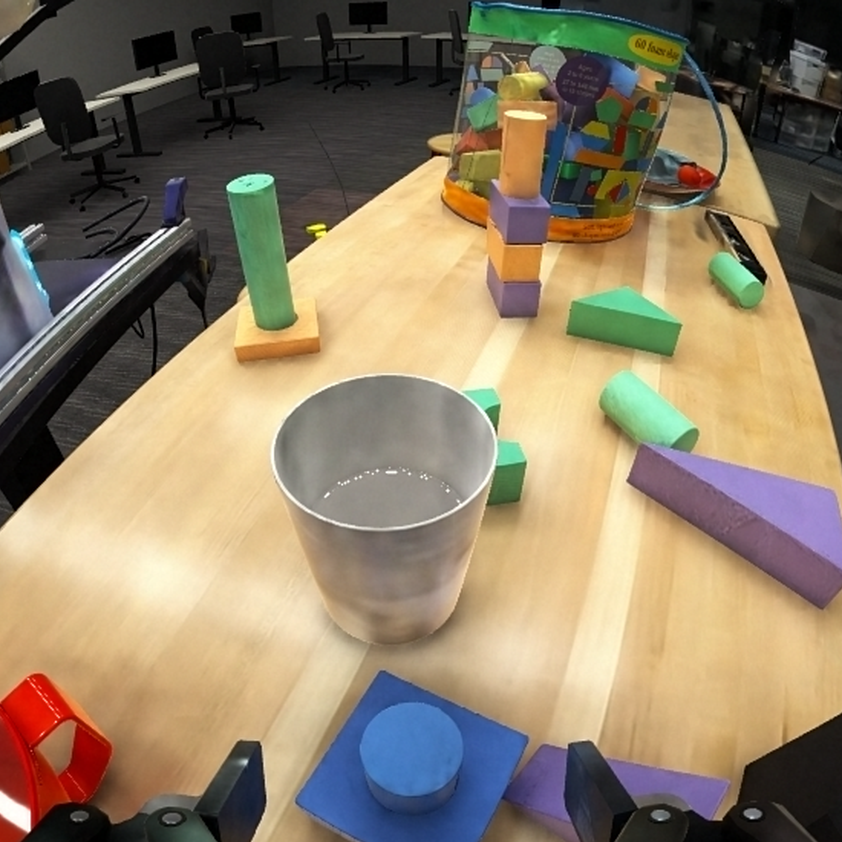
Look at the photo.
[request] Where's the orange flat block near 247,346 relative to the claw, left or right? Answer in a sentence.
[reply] I'd say left.
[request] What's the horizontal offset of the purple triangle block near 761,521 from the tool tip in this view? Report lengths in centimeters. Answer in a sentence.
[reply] It comes to 21.7 centimeters to the right.
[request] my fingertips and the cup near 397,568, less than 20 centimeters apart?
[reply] Yes.
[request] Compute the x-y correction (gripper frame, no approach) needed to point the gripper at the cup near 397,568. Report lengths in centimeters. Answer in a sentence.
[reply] The alignment correction needed for the cup near 397,568 in gripper coordinates is 0.7 centimeters to the left and 4.0 centimeters up.
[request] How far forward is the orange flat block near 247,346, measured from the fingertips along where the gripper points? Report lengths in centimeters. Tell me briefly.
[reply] About 33.2 centimeters.
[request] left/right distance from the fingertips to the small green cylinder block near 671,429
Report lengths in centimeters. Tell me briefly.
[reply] Around 18.0 centimeters to the right.
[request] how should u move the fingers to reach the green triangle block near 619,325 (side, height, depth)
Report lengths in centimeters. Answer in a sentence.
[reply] Move 18.9 centimeters to the right, 20.8 centimeters up and 34.9 centimeters forward.
